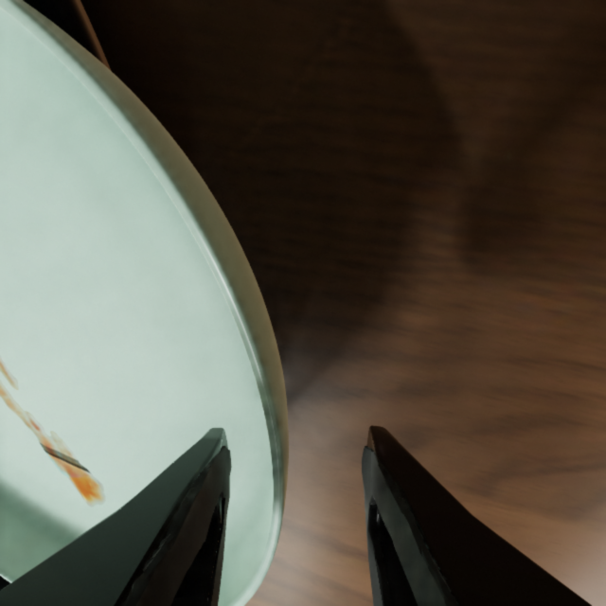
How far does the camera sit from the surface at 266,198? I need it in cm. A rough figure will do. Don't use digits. twelve centimetres
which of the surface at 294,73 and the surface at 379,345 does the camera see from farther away the surface at 379,345
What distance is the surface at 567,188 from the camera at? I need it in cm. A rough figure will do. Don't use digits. eleven centimetres
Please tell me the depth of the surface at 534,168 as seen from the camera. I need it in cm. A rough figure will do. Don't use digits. eleven centimetres
